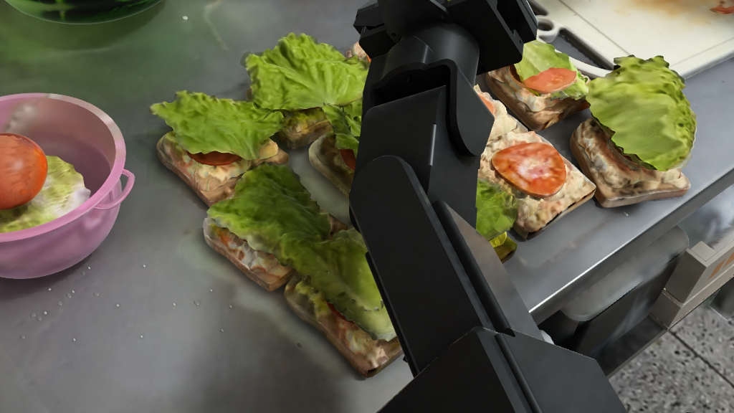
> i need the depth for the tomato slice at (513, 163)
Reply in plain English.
The depth is 70.3 cm.
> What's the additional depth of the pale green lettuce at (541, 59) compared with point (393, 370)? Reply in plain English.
The gap is 20.0 cm.
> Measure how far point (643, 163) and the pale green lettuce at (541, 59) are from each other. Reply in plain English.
Around 16.3 cm.
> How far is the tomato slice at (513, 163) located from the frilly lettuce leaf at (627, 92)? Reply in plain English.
That's roughly 12.5 cm.
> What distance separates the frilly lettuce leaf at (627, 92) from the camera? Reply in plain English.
Its depth is about 71.6 cm.
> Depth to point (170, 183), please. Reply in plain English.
Depth: 70.2 cm.
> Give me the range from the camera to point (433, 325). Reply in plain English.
39.5 cm, roughly.
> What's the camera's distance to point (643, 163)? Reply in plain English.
That's 69.2 cm.
